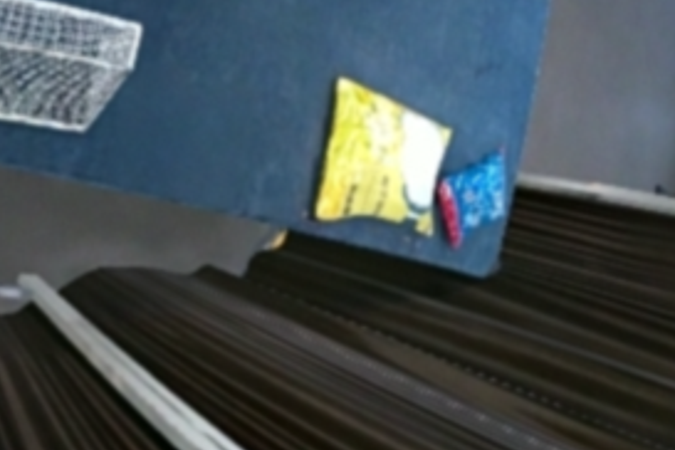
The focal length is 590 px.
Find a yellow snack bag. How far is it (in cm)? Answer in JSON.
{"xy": [362, 154], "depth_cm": 74.5}
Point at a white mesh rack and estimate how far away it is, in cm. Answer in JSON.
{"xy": [110, 90], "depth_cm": 48.7}
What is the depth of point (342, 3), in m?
0.711
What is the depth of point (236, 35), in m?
0.631
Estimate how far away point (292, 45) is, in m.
0.682
